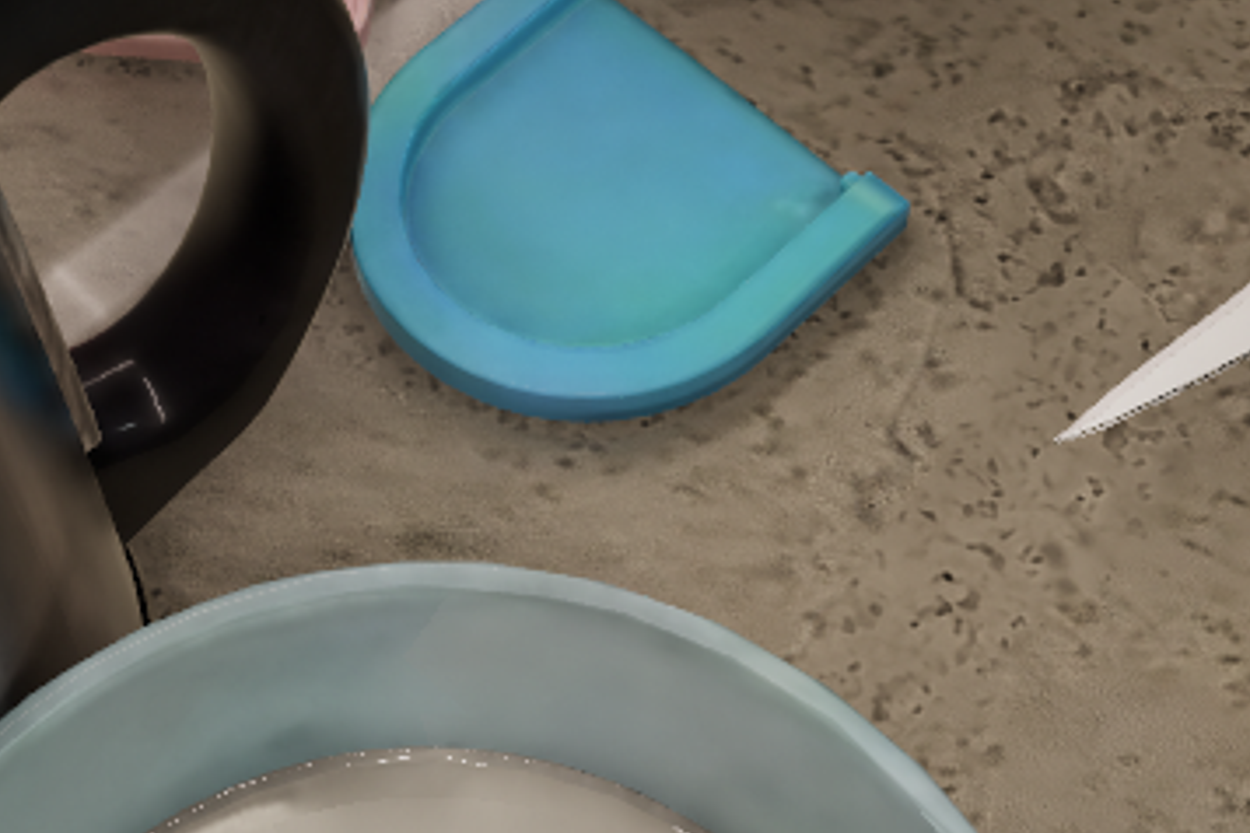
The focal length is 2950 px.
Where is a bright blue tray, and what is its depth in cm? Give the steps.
Pixel: (656, 236)
Opposite edges: (393, 73), (763, 359)
Apparent span = √((763 − 393)² + (359 − 73)²) = 468 px
Actual span ≈ 11.1 cm
Distance = focal length × actual span / apparent span = 2950 × 11.1 / 468 = 70.0 cm
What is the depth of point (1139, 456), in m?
0.637
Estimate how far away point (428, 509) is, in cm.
63.7
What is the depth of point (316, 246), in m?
0.564
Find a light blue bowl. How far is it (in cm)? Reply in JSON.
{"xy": [414, 680], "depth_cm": 53.8}
